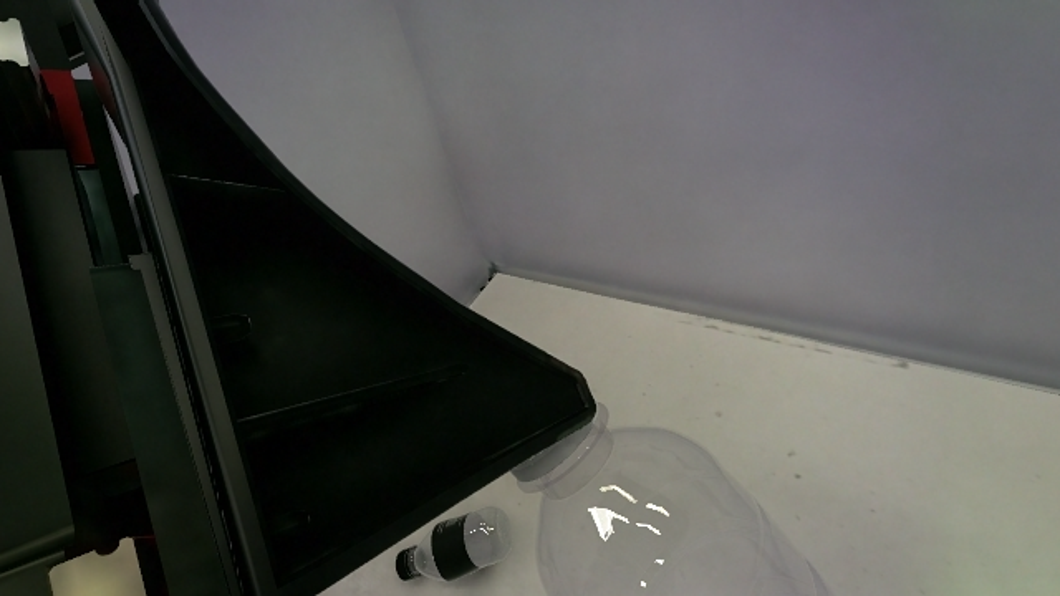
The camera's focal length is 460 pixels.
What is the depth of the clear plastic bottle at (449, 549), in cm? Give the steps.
Physical size ≈ 12.7 cm
Opposite edges: (406, 568), (509, 525)
Size in pixels = √((509 − 406)² + (568 − 525)²) = 112 px
Depth = focal length × physical size ÷ size in pixels = 460 × 12.7 ÷ 112 = 52.2 cm
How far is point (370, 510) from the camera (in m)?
0.082
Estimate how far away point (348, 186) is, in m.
0.659
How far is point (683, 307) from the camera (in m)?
0.763
